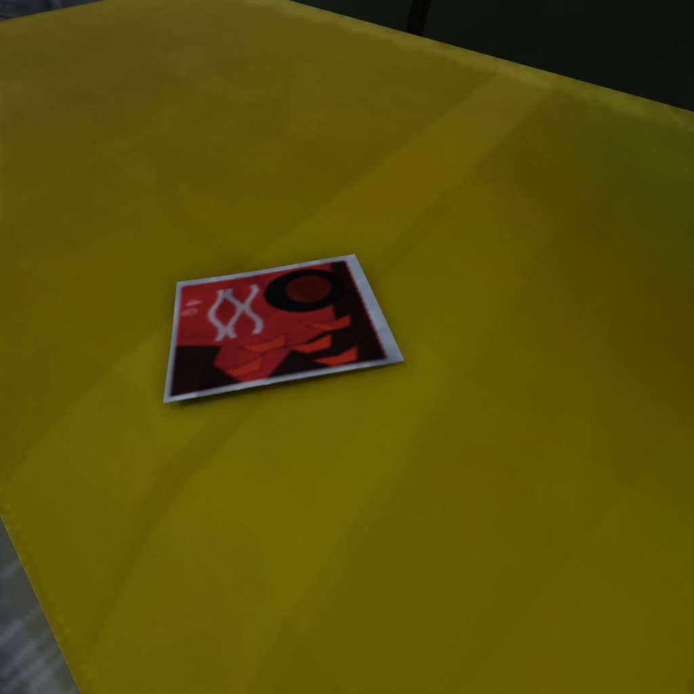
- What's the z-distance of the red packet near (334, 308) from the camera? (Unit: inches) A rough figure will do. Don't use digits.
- Four inches.
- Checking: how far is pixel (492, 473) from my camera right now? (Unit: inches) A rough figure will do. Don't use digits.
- Three inches.
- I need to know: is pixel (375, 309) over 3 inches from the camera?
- Yes.
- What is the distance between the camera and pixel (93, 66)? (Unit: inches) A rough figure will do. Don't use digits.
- Nine inches.
